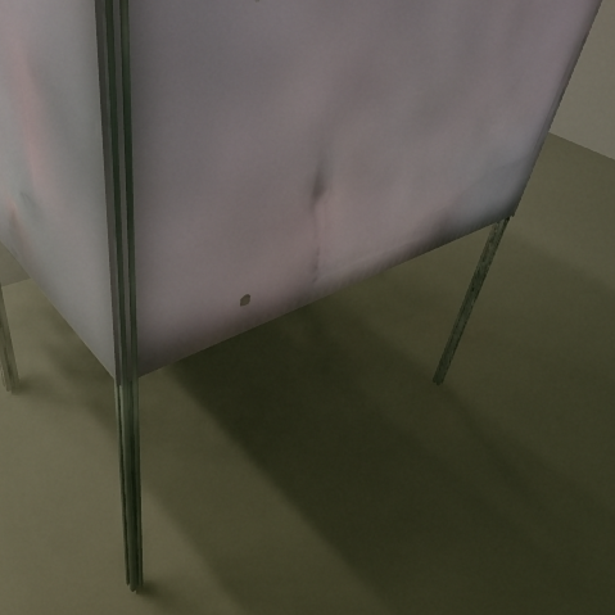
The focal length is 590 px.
How much distance separates the camera from the spot at pixel (152, 389)? Answer: 1.90 m
How much distance separates the camera from the spot at pixel (432, 578)? Answer: 1.54 m
How much distance separates the camera from the spot at pixel (286, 375)? Answer: 2.05 m
How much distance separates the camera from the spot at pixel (258, 593)? Answer: 1.44 m
How much distance separates the camera from the spot at pixel (180, 312)? Answer: 0.98 m
